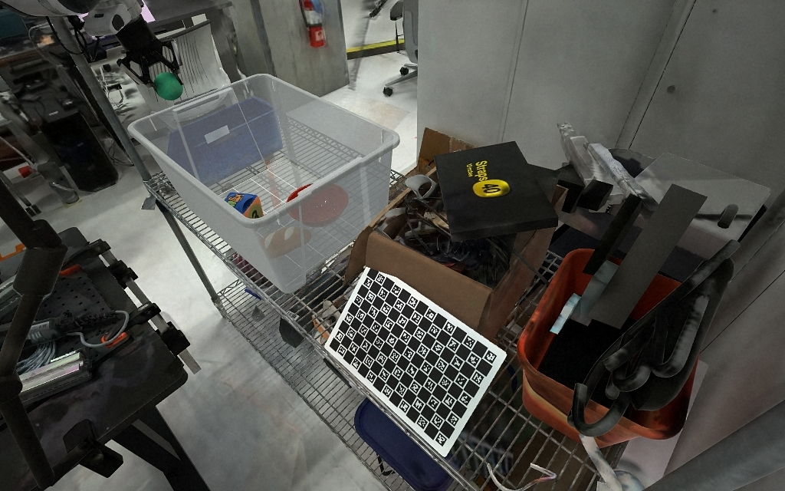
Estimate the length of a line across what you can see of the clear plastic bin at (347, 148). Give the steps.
Physical size ≈ 42.1 cm
Edge pixels: (204, 222), (322, 98)
Size in pixels = sqrt((322 - 204)^2 + (222 - 98)^2) = 171 px
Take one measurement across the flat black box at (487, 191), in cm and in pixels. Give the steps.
Physical size ≈ 16.7 cm
Edge pixels: (443, 200), (538, 183)
Size in pixels = sqrt((538 - 443)^2 + (200 - 183)^2) = 97 px
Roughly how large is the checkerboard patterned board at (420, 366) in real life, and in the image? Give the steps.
Physical size ≈ 29.7 cm
Edge pixels: (342, 313), (476, 405)
Size in pixels = sqrt((476 - 342)^2 + (405 - 313)^2) = 163 px
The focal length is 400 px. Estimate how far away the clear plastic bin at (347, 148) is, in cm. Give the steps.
Distance from the camera = focal length * physical size / size in pixels = 400 * 42.1 / 171 = 98.5 cm
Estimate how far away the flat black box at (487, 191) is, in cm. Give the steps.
Distance from the camera = focal length * physical size / size in pixels = 400 * 16.7 / 97 = 68.9 cm
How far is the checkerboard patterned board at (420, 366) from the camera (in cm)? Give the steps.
Distance from the camera = focal length * physical size / size in pixels = 400 * 29.7 / 163 = 72.9 cm
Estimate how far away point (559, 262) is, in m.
1.242
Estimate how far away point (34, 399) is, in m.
0.680
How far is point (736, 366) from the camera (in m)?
0.683
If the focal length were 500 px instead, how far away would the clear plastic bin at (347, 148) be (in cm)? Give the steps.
Distance from the camera = focal length * physical size / size in pixels = 500 * 42.1 / 171 = 123.1 cm
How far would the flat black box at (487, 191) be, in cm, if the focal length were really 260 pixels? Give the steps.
Distance from the camera = focal length * physical size / size in pixels = 260 * 16.7 / 97 = 44.8 cm
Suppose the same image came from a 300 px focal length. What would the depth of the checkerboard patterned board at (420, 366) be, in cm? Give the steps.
Distance from the camera = focal length * physical size / size in pixels = 300 * 29.7 / 163 = 54.7 cm
